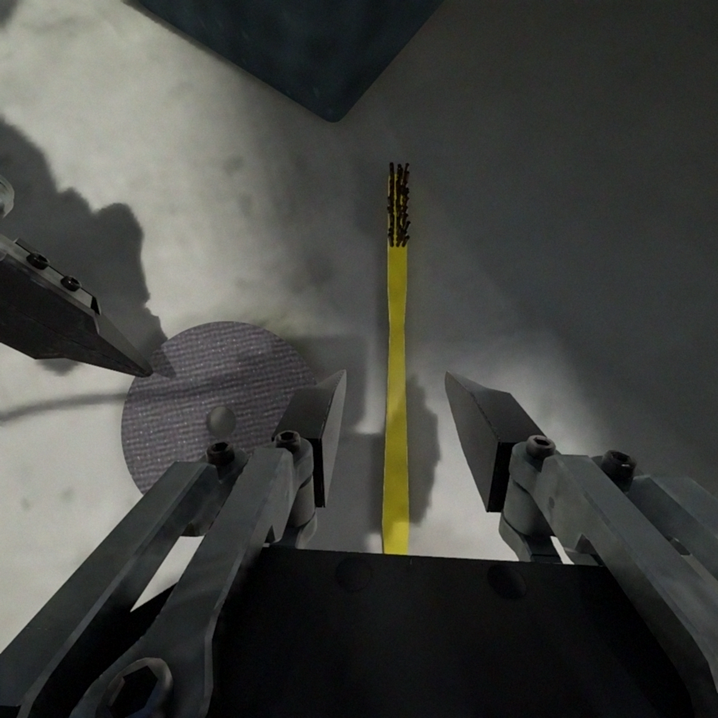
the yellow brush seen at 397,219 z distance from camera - 16.9 cm
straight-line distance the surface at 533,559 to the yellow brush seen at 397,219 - 15.2 cm
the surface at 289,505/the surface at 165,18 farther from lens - the surface at 165,18
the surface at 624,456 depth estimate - 6.4 cm
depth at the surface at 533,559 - 6.5 cm
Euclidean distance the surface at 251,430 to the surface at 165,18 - 25.3 cm
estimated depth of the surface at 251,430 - 16.9 cm
